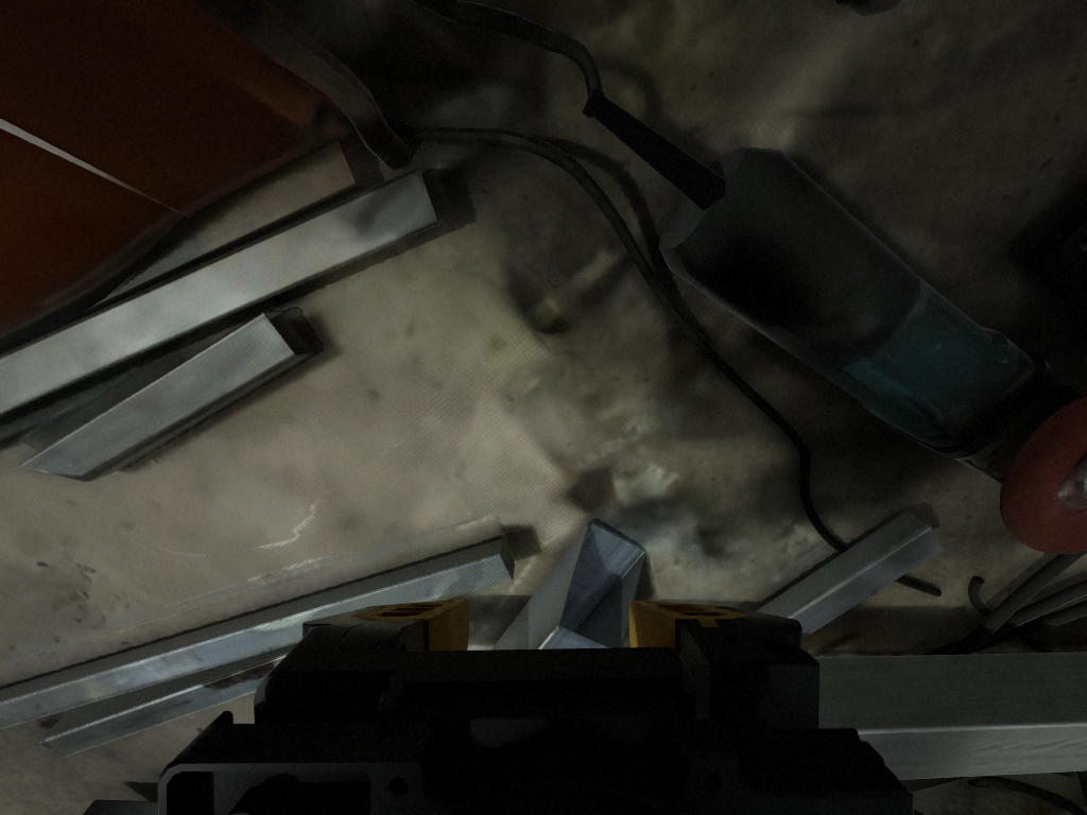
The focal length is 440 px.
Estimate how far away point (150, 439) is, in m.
0.265
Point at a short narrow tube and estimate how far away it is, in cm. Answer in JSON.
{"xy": [89, 451], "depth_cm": 26.6}
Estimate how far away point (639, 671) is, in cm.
7.1
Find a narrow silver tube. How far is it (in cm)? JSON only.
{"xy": [492, 571], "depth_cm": 29.1}
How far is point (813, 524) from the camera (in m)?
0.314
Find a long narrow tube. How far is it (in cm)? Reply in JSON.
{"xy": [73, 361], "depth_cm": 23.8}
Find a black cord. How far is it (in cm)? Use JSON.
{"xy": [468, 133], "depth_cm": 20.7}
